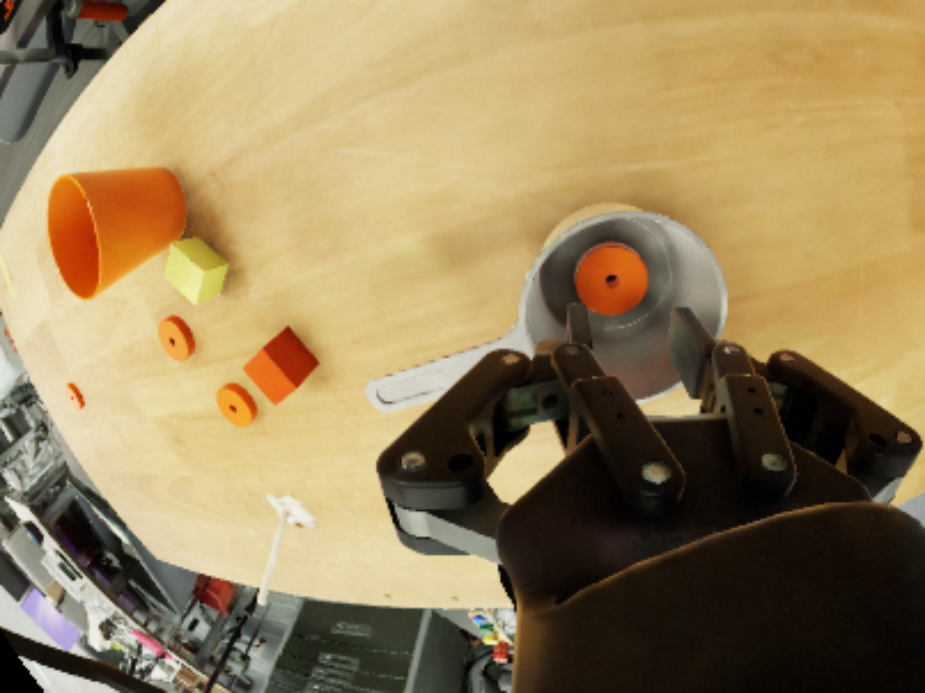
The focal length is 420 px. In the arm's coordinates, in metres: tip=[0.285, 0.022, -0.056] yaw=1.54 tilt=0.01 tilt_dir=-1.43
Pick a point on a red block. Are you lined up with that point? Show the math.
Red block: pixel (274, 359)
Where the gripper would land: (613, 290)
Gap right in the image ≈ -0.193 m
Gap up in the image ≈ -0.038 m
Image right, in the arm's axes = (cos(yaw), sin(yaw)) = (cos(1.54), sin(1.54)) = (0.031, 1.000)
Image up, in the arm's axes = (-sin(yaw), cos(yaw)) = (-1.000, 0.031)
Move = gap right × image right + gap up × image up = -0.193 × (0.031, 1.000) + (-0.038) × (-1.000, 0.031) = (0.032, -0.194) m
Goal = tip + move = (0.285, 0.022) + (0.032, -0.194) = (0.317, -0.172) m
Distance to move = √(0.032² + (-0.194)²) = 0.197 m
Lined up (within 0.02 m)? 0.197 ≥ 0.02, so no
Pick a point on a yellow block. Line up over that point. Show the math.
Yellow block: pixel (196, 265)
Where the gripper would land: (613, 290)
Gap right in the image ≈ -0.244 m
Gap up in the image ≈ 0.022 m
Image right, in the arm's axes = (cos(yaw), sin(yaw)) = (cos(1.54), sin(1.54)) = (0.031, 1.000)
Image up, in the arm's axes = (-sin(yaw), cos(yaw)) = (-1.000, 0.031)
Move = gap right × image right + gap up × image up = -0.244 × (0.031, 1.000) + 0.022 × (-1.000, 0.031) = (-0.030, -0.243) m
Goal = tip + move = (0.285, 0.022) + (-0.030, -0.243) = (0.255, -0.221) m
Distance to move = √((-0.030)² + (-0.243)²) = 0.245 m
Lined up before the move (within 0.02 m)? 0.245 ≥ 0.02, so no
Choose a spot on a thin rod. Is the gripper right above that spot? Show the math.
Thin rod: pixel (290, 512)
Where the gripper would land: (613, 290)
Gap right in the image ≈ -0.264 m
Gap up in the image ≈ -0.223 m
Image right, in the arm's axes = (cos(yaw), sin(yaw)) = (cos(1.54), sin(1.54)) = (0.031, 1.000)
Image up, in the arm's axes = (-sin(yaw), cos(yaw)) = (-1.000, 0.031)
Move = gap right × image right + gap up × image up = -0.264 × (0.031, 1.000) + (-0.223) × (-1.000, 0.031) = (0.215, -0.271) m
Goal = tip + move = (0.285, 0.022) + (0.215, -0.271) = (0.500, -0.249) m
Distance to move = √(0.215² + (-0.271)²) = 0.346 m
Lined up (within 0.02 m)? 0.346 ≥ 0.02, so no
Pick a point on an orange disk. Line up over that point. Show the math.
Orange disk: pixel (232, 402)
Where the gripper would land: (613, 290)
Gap right in the image ≈ -0.269 m
Gap up in the image ≈ -0.093 m
Image right, in the arm's axes = (cos(yaw), sin(yaw)) = (cos(1.54), sin(1.54)) = (0.031, 1.000)
Image up, in the arm's axes = (-sin(yaw), cos(yaw)) = (-1.000, 0.031)
Move = gap right × image right + gap up × image up = -0.269 × (0.031, 1.000) + (-0.093) × (-1.000, 0.031) = (0.085, -0.272) m
Goal = tip + move = (0.285, 0.022) + (0.085, -0.272) = (0.370, -0.250) m
Distance to move = √(0.085² + (-0.272)²) = 0.285 m
Lined up before the move (within 0.02 m)? 0.285 ≥ 0.02, so no
